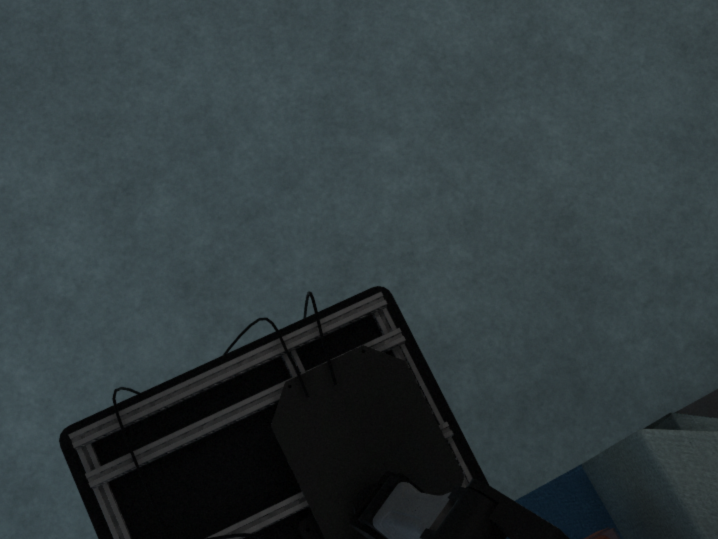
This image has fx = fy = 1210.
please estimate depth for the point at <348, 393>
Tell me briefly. Estimated at 1.60 m.
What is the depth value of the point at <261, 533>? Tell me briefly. About 1.61 m from the camera.
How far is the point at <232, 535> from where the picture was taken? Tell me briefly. 1.24 m.
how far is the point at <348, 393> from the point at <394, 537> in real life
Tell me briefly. Around 0.24 m, point to point.
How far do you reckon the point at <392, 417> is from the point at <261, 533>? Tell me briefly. Just about 0.23 m.
